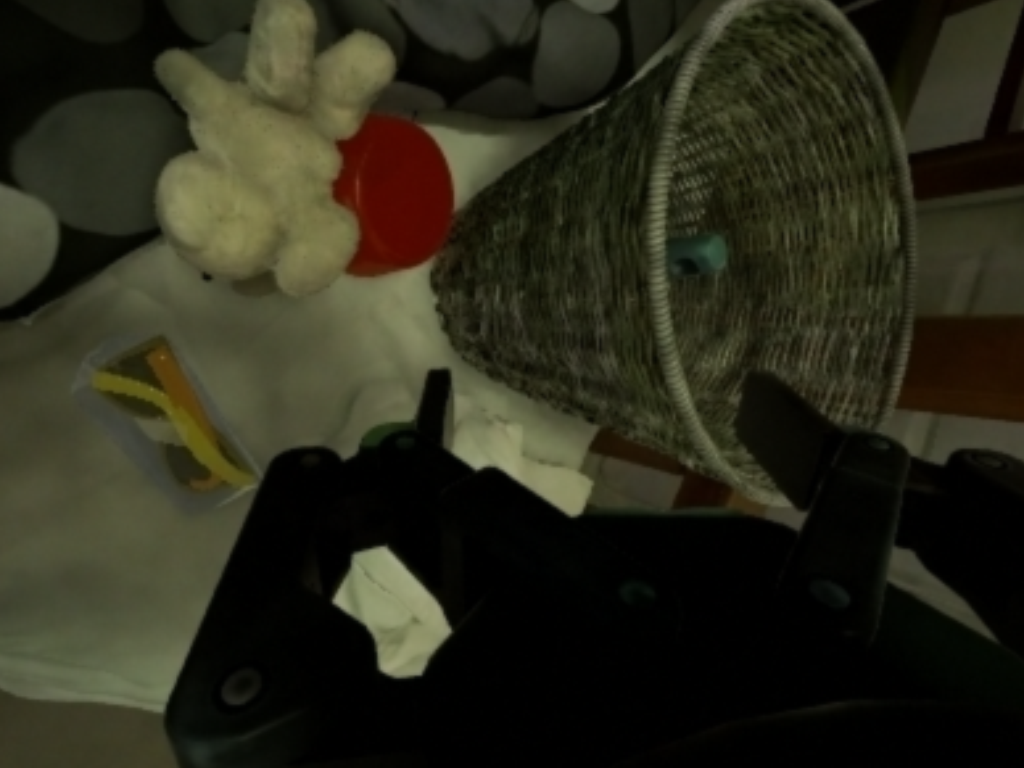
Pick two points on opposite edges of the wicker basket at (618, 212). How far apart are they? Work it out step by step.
Physical span: about 29.1 cm
Edge pixels: (557, 408), (902, 141)
Apparent span = sqrt((902 - 557)^2 + (408 - 141)^2) = 436 px
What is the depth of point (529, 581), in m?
0.080
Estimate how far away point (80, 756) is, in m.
0.985
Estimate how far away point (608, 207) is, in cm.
25.8
